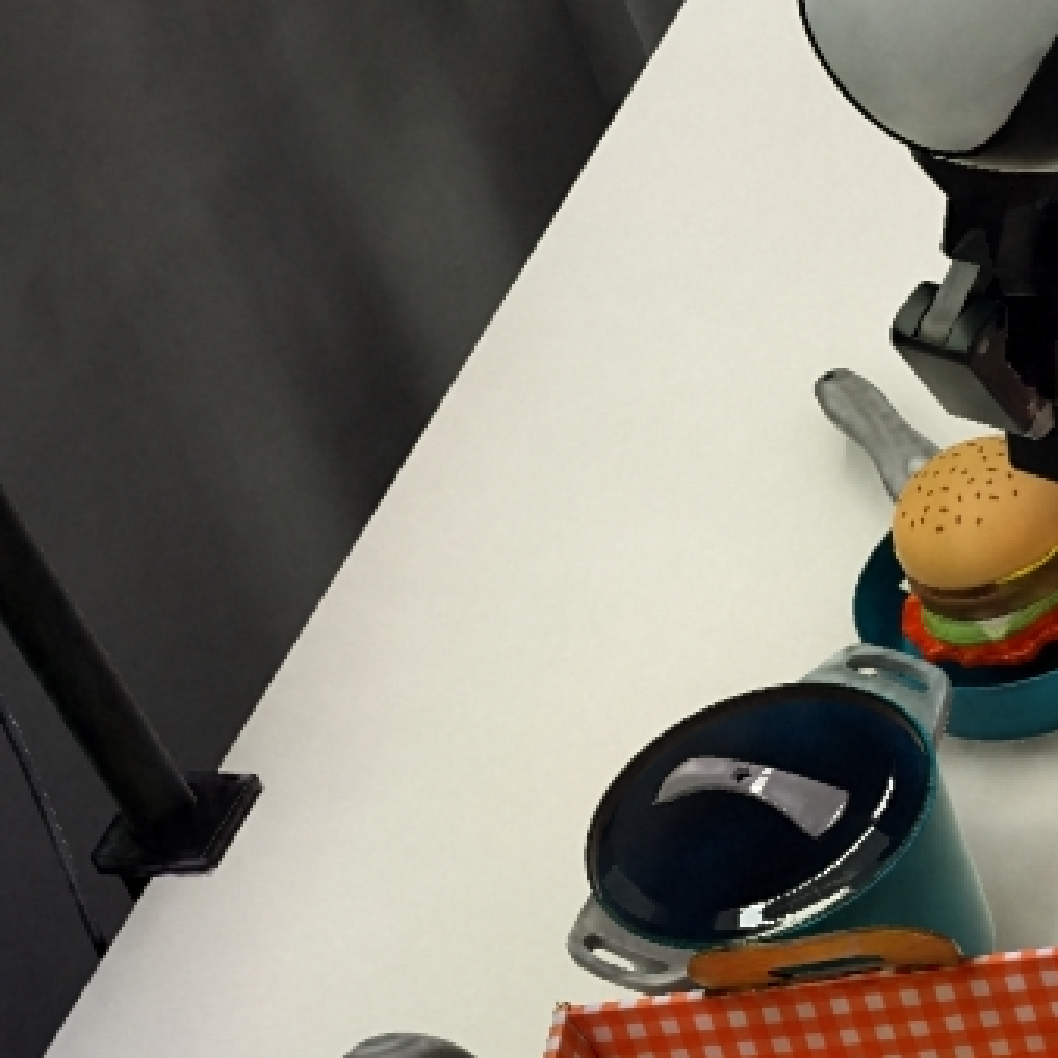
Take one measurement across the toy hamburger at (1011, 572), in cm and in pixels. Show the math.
Physical size: about 7.8 cm
Edges: (997, 433), (1021, 664)
Apparent size = sqrt((1021 - 997)^2 + (664 - 433)^2) = 232 px
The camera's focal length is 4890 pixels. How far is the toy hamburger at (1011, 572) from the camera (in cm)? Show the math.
Depth = focal length * physical size / apparent size = 4890 * 7.8 / 232 = 164.4 cm
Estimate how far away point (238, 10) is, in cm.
266.4
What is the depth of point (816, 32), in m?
1.21
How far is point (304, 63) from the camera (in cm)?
272.6
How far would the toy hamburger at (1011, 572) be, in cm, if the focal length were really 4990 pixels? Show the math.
Depth = focal length * physical size / apparent size = 4990 * 7.8 / 232 = 167.8 cm
